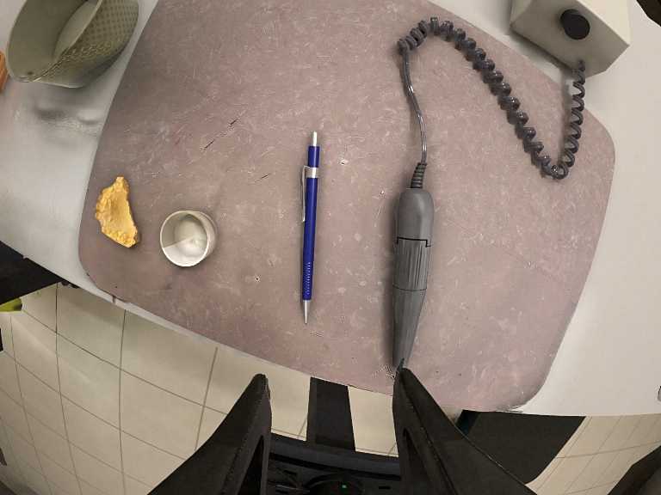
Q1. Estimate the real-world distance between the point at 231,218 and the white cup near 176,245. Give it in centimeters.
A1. 5.7

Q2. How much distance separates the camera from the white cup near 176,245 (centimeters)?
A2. 25.4

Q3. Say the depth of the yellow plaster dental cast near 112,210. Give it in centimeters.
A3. 24.3

